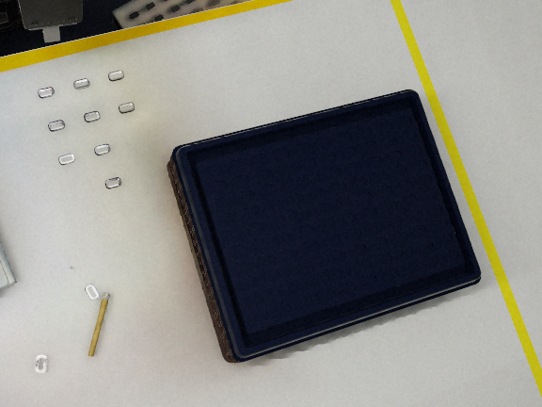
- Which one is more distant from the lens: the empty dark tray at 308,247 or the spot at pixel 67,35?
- The spot at pixel 67,35, it's more distant.
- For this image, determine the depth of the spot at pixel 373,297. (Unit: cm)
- It's 72.7 cm away.
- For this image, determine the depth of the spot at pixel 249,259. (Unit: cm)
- Maybe 70.4 cm.
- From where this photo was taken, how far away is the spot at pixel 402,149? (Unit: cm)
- The spot at pixel 402,149 sits about 76.0 cm away.
